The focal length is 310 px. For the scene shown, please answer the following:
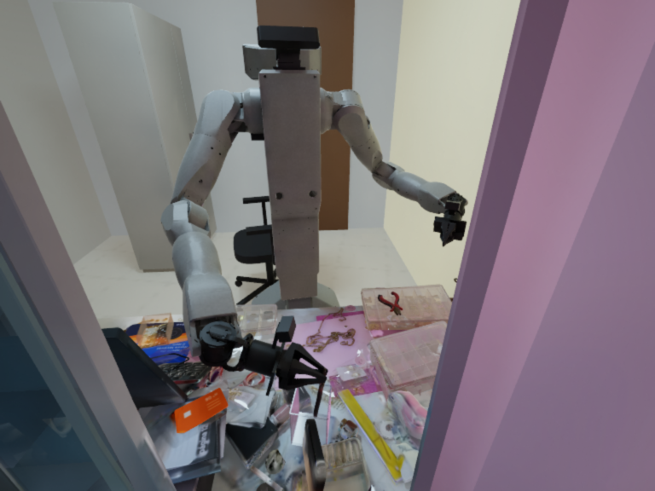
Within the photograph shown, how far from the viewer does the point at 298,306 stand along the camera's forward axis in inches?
55.28

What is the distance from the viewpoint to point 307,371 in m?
0.56

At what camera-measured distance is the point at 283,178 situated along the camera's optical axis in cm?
105.3

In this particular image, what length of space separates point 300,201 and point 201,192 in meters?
0.33

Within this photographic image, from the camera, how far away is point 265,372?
0.57 m

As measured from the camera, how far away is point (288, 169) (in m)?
1.04

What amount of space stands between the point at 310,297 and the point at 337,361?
0.57 meters

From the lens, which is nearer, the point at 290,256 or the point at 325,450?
the point at 325,450

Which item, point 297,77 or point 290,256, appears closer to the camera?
point 297,77

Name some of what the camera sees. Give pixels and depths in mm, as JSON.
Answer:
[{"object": "open jewellery case", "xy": [327, 470], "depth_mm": 589}, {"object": "pink paper sheet", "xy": [335, 352], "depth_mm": 878}, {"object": "yellow plastic strip", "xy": [360, 416], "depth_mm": 700}]

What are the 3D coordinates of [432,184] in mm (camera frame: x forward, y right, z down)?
(1207, 416, -241)

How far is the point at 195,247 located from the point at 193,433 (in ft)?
1.26

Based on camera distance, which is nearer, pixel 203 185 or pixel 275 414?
pixel 275 414

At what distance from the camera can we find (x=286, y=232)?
3.970ft

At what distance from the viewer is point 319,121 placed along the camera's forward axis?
995mm

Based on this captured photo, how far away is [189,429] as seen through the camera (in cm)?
52.9

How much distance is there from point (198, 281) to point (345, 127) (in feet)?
2.55

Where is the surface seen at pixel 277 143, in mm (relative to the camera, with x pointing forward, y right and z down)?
(998, -163, -333)
